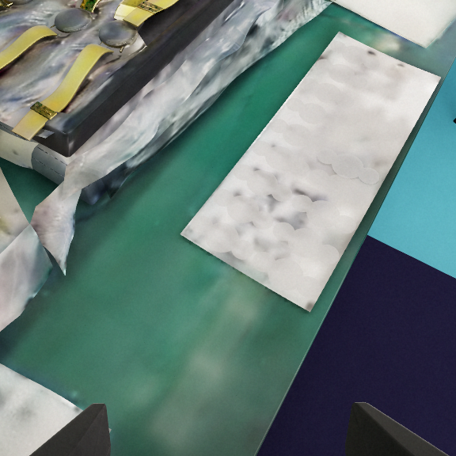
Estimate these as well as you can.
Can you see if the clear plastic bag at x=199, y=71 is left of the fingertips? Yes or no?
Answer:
yes
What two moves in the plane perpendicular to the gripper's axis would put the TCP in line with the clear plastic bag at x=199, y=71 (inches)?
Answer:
left by 0.5 in, up by 4.2 in
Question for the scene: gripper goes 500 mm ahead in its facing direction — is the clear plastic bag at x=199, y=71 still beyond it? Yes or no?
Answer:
no
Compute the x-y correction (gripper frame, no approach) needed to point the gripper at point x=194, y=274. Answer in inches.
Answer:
left by 0.7 in, down by 3.8 in
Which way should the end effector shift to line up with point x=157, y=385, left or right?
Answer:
left
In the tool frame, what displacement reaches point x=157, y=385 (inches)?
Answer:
left by 2.0 in, down by 6.9 in, forward by 8.7 in
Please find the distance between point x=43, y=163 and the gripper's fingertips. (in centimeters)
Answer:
roughly 40.6 cm
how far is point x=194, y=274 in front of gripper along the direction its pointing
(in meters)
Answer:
roughly 0.303 m
